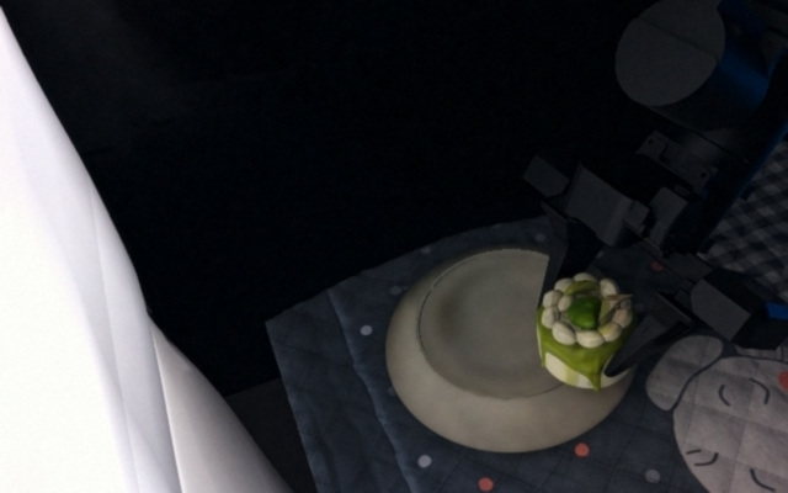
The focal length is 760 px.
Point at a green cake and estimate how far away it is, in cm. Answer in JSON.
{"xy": [592, 317], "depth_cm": 47.4}
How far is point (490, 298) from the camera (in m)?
0.598
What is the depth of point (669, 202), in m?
0.399
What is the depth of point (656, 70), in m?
0.382
